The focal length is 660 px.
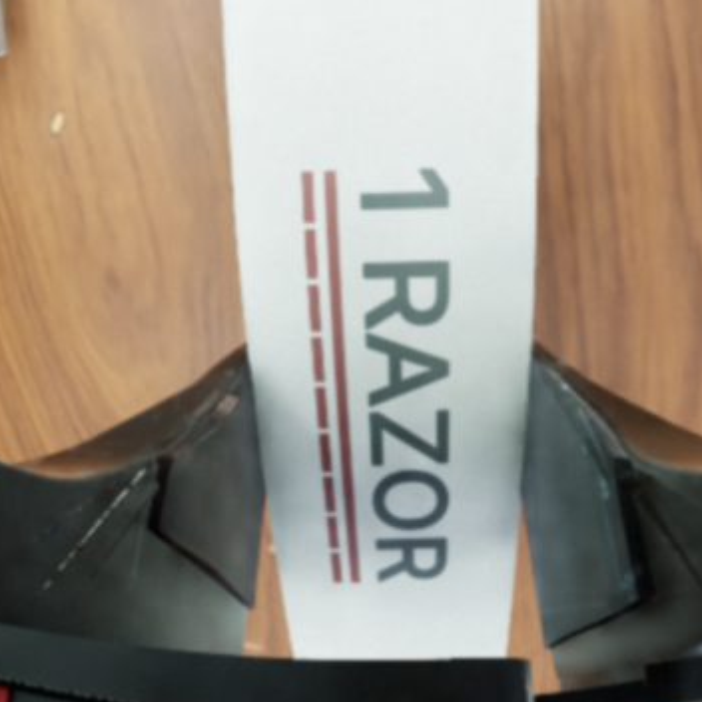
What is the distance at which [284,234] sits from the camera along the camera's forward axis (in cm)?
12.0

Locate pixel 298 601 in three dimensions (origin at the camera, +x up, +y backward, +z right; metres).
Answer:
(-0.061, -0.154, -0.013)

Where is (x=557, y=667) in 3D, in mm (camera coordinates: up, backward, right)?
(-61, -112, 38)

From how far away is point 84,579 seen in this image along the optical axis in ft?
0.20

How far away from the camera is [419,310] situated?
12.4 centimetres

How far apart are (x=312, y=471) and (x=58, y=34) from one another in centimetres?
14.7

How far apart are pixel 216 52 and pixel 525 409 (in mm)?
127

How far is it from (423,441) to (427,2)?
0.277ft

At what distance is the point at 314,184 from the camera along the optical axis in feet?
0.38

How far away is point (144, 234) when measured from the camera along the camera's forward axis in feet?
0.64

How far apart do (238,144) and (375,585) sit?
4.03 inches

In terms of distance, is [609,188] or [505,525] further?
[609,188]

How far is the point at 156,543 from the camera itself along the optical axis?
0.08 metres

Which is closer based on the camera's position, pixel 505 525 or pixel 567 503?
pixel 567 503

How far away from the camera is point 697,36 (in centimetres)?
15.5

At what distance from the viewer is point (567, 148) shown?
0.17 metres

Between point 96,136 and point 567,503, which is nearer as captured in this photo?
point 567,503
